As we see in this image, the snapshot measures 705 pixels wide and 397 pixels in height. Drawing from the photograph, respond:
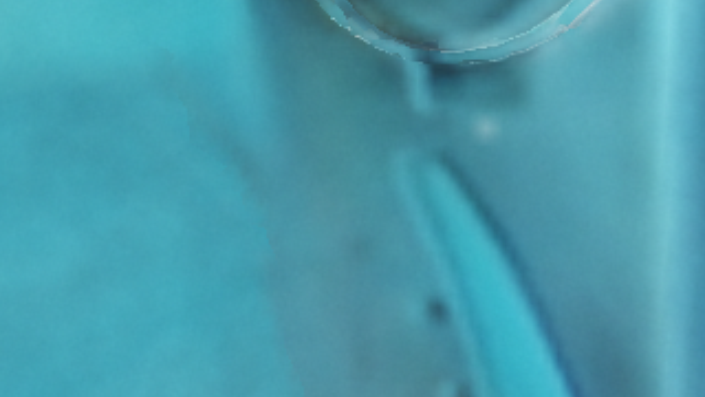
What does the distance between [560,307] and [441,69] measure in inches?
0.86

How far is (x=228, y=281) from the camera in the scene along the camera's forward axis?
6.6 cm

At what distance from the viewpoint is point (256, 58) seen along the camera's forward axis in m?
0.07

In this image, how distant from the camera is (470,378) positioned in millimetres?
71

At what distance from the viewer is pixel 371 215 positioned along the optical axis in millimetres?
67

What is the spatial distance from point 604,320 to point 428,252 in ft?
0.05

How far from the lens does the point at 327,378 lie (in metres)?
0.07

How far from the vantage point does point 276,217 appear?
0.221 feet

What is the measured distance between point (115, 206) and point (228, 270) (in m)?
0.01

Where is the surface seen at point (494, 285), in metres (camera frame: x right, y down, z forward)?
(0.012, 0.007, 0.065)

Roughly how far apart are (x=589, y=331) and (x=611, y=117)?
0.061 feet

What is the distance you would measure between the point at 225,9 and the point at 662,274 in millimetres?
40

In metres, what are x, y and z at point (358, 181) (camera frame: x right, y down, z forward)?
(0.001, -0.001, 0.067)

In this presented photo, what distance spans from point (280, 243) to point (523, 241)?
0.02 metres

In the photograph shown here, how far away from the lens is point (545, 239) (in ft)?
0.20

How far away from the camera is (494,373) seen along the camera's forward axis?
0.227ft

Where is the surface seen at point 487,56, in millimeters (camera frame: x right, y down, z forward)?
(10, -11, 57)

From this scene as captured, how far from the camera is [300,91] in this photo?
0.215ft
